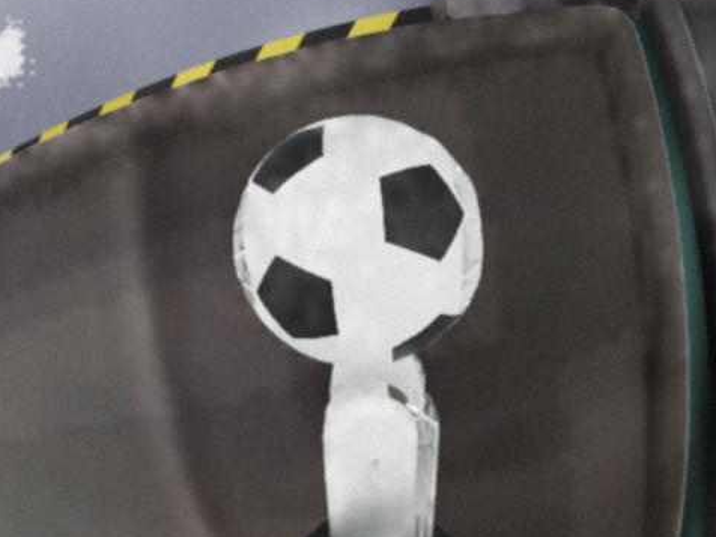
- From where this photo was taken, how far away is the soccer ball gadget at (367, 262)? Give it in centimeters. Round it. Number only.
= 9
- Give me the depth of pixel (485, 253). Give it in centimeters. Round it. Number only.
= 21
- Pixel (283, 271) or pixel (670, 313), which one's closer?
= pixel (283, 271)
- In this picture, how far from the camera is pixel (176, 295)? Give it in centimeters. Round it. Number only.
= 23
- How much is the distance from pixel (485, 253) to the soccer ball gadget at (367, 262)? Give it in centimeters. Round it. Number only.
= 13
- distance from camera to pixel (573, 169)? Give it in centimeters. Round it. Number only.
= 21
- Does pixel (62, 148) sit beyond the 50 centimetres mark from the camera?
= no
